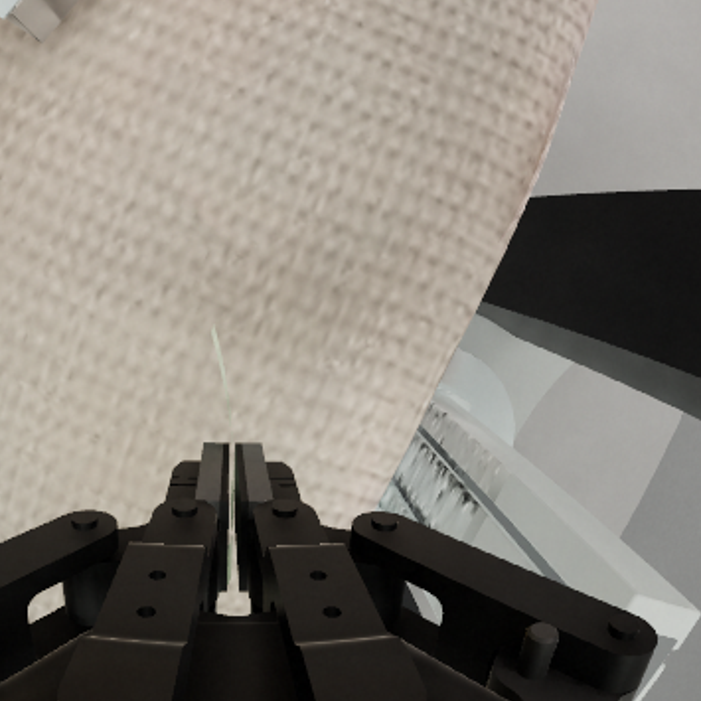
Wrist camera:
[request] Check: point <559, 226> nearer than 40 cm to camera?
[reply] No.
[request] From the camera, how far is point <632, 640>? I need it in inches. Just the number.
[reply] 3.0
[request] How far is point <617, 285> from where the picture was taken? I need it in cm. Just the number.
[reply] 46.8
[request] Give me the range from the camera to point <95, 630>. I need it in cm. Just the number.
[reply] 6.4
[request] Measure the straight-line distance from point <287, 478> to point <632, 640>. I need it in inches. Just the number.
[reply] 3.4
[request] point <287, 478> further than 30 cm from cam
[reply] No.
